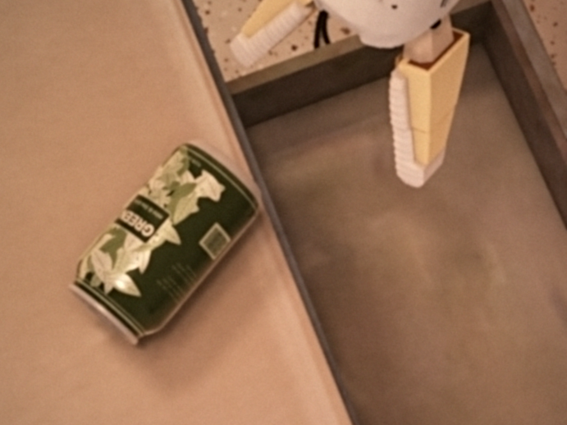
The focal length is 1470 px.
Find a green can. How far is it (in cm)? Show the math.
Pixel: (148, 239)
Edge pixels: (98, 318), (234, 161)
Size in the image = sqrt((234 - 98)**2 + (318 - 161)**2) = 208 px
True size ~ 12.8 cm
Depth = focal length * true size / size in the image = 1470 * 12.8 / 208 = 90.5 cm
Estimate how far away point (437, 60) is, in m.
0.80
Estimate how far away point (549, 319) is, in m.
1.38
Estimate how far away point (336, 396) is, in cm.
91.2
